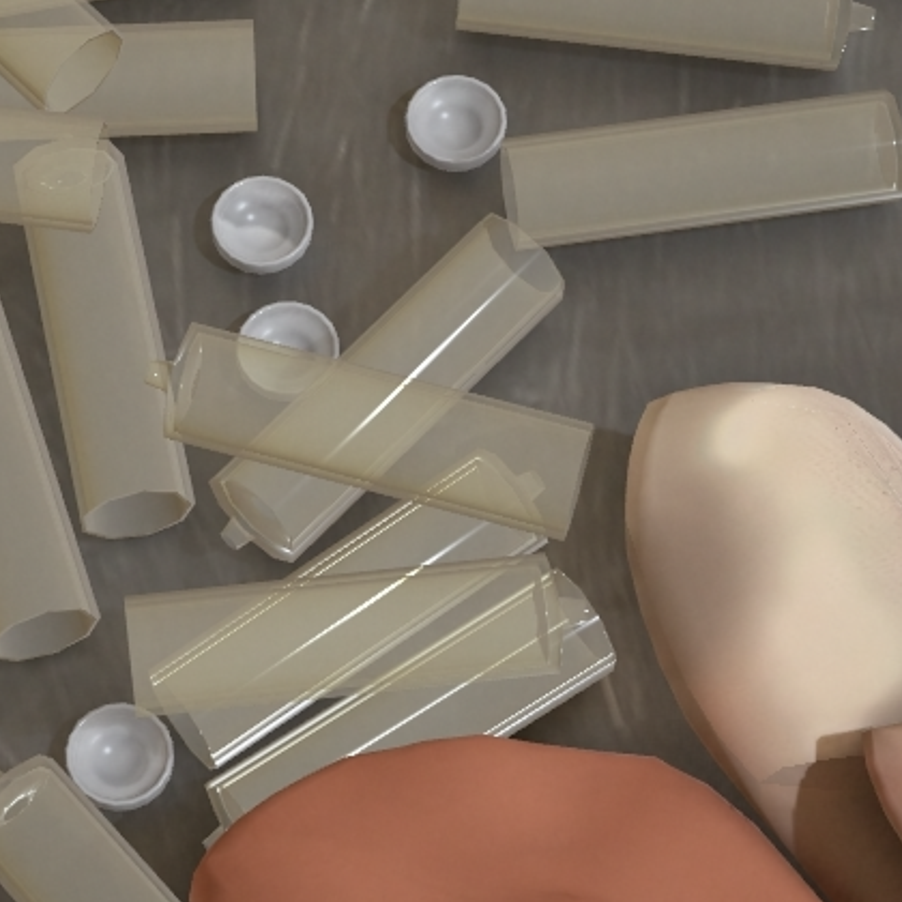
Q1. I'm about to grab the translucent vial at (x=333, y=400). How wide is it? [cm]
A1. about 1.4cm

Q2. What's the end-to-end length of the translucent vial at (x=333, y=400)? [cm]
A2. about 5.4cm

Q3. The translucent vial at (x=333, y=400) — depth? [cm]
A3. about 46.4cm

